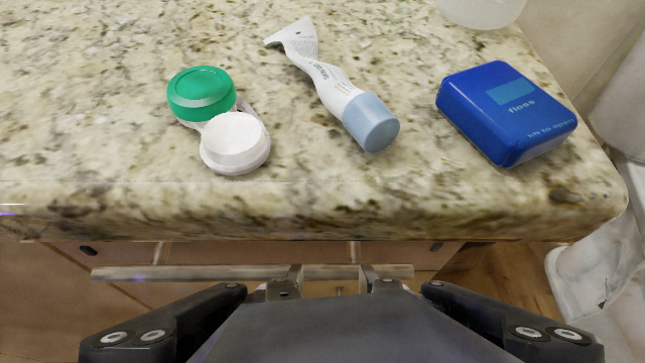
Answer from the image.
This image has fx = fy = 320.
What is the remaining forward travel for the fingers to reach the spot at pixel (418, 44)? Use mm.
Around 25 mm to go.

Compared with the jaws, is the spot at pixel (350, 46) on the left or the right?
I'd say right.

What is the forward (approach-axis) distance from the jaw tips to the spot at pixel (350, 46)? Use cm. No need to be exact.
2 cm or so.

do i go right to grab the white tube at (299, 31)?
Nope

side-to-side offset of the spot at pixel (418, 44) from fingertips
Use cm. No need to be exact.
Something like 6 cm to the right.

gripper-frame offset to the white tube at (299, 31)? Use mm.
It's 19 mm to the left, 150 mm up and 17 mm forward.

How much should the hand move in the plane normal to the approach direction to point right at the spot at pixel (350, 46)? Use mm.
Aligning the claw with the spot at pixel (350, 46) in the gripper's own frame takes 13 mm to the right and 143 mm up.

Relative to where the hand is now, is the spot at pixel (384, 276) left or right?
I'd say right.

